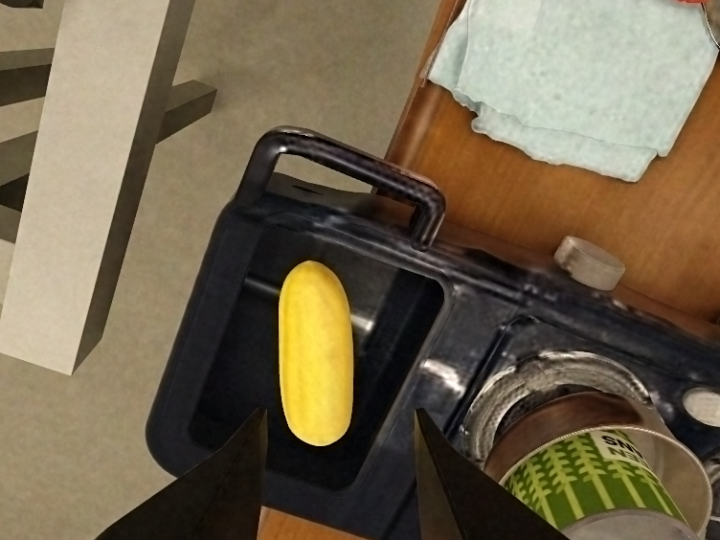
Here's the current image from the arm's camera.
Find the depth of the surface at column 197, row 410. Report lengths in inches. Leave out the unit. 11.8
Given the surface at column 46, row 100 and the surface at column 300, row 146, return the one farther from the camera. surface at column 46, row 100
What distance is the yellow corn cob seen at column 320, row 302 from the camera at? Report lengths in inches. Leave out the unit. 9.8
what depth is the surface at column 22, row 56 at
Report lengths in inches. Leave out the unit. 26.4
If you measured from the camera, would the surface at column 584, row 447 or the surface at column 135, row 165 be closer? surface at column 584, row 447
